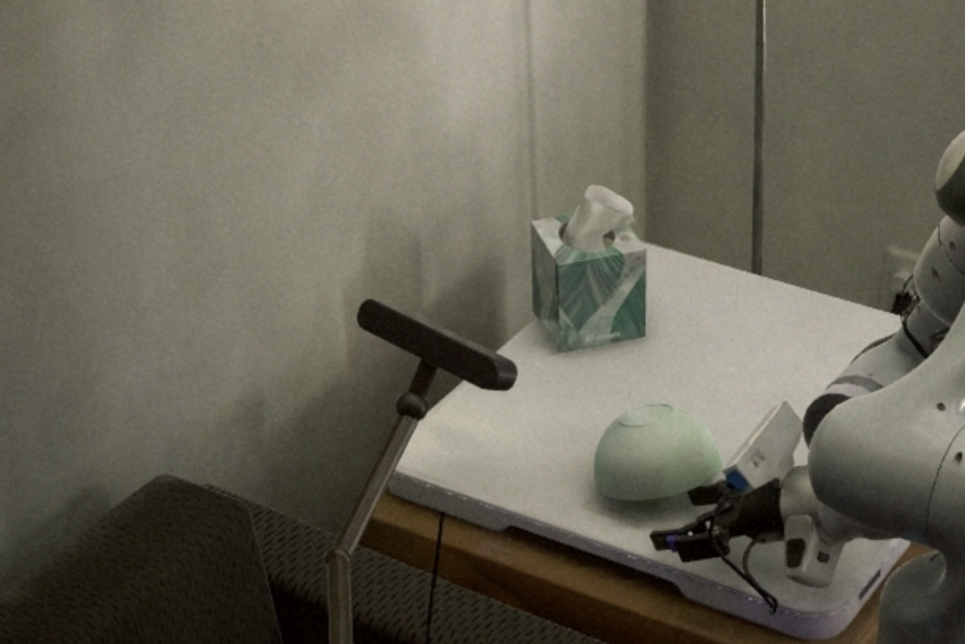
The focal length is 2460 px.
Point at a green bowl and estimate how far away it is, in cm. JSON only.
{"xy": [671, 446], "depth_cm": 275.1}
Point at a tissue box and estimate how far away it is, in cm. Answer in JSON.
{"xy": [565, 304], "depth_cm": 304.0}
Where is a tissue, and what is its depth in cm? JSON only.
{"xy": [589, 225], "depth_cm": 303.9}
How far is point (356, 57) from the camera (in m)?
2.992
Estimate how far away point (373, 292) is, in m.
3.179
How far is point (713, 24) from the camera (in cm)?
356.8
